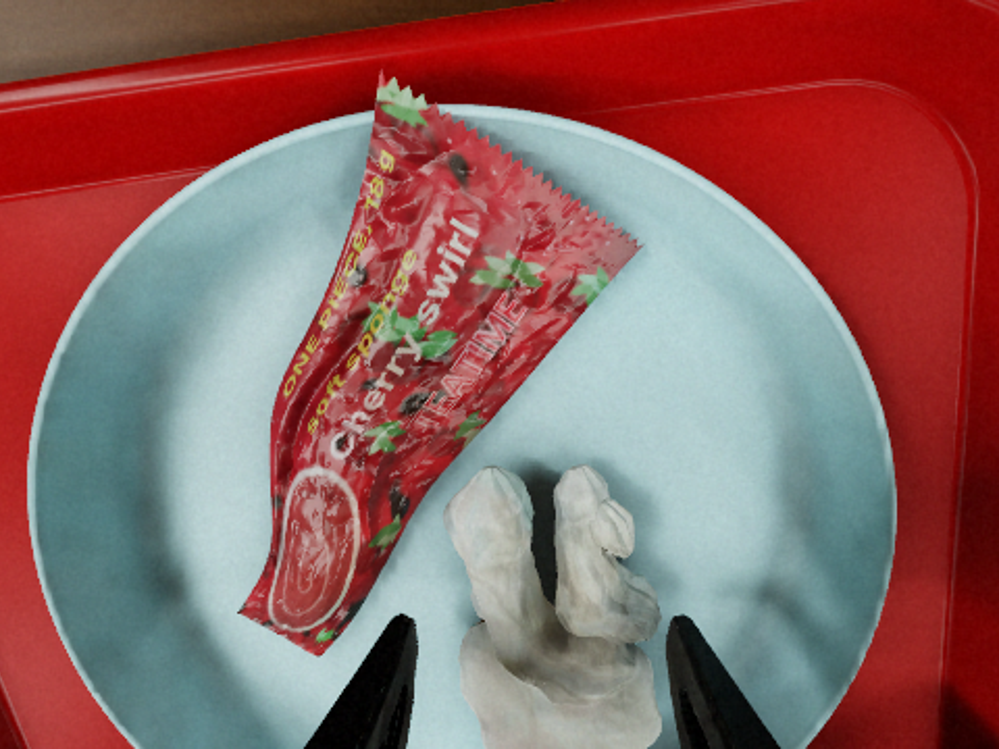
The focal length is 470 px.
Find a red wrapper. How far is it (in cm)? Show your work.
Position in the image: (379, 408)
Edges: (270, 514), (511, 159)
Span in the image = √((511 - 270)² + (514 - 159)²) = 429 px
Actual span ≈ 9.6 cm
Distance = focal length × actual span / span in the image = 470 × 9.6 / 429 = 10.5 cm
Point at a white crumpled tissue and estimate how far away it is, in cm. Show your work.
Position in the image: (548, 681)
Edges: (474, 609), (657, 605)
Span in the image = √((657 - 474)² + (609 - 605)²) = 183 px
Actual span ≈ 4.3 cm
Distance = focal length × actual span / span in the image = 470 × 4.3 / 183 = 11.0 cm
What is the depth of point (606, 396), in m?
0.114
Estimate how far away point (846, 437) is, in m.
0.103
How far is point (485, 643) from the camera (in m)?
0.120
